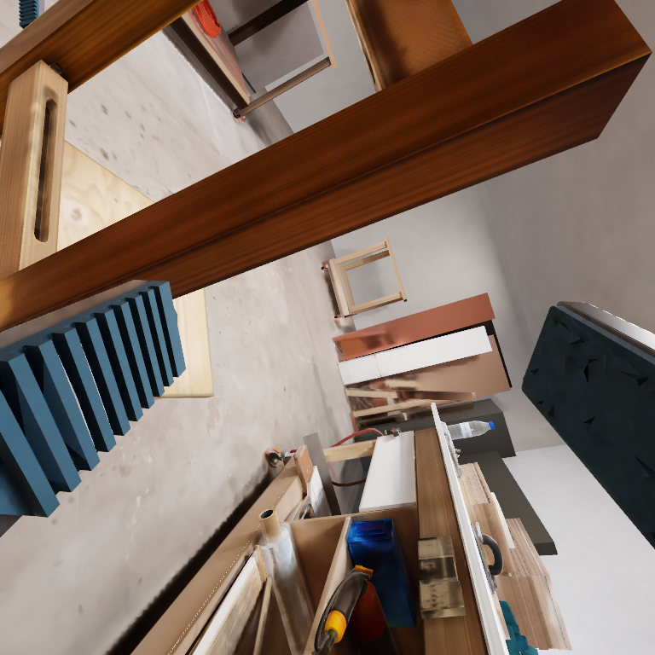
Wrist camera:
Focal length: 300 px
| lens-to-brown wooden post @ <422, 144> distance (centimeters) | 13.7 |
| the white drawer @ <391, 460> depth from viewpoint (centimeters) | 115.3 |
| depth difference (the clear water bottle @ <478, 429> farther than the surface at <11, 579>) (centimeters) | 70.3 |
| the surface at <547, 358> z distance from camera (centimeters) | 6.4 |
